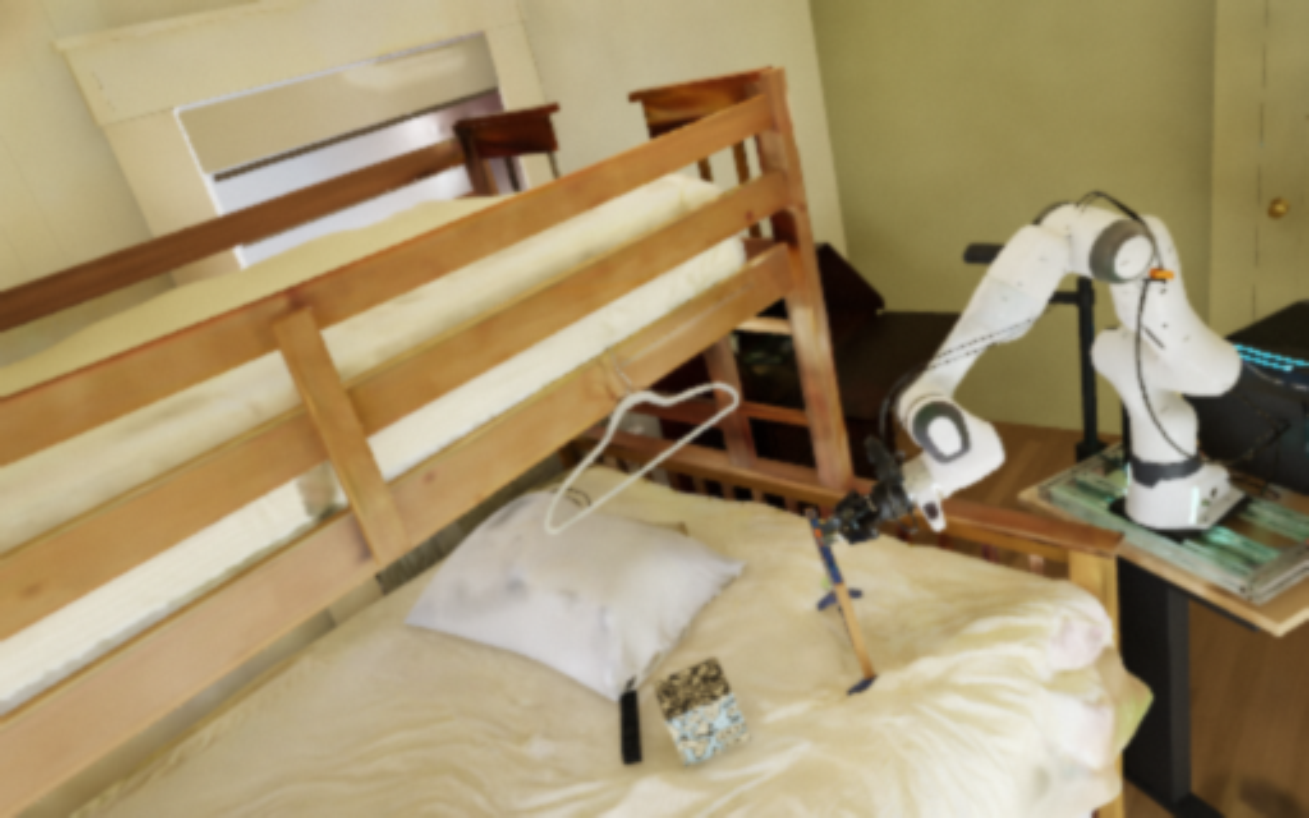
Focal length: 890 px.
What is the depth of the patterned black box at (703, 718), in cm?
153.7
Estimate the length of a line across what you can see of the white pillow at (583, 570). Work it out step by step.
Actual size: about 37.5 cm
Edge pixels: (549, 664), (605, 511)
Apparent size = sqrt((605 - 549)^2 + (664 - 511)^2) = 163 px
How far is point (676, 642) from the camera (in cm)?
188.9
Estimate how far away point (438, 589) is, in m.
2.111
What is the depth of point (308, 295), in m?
1.092
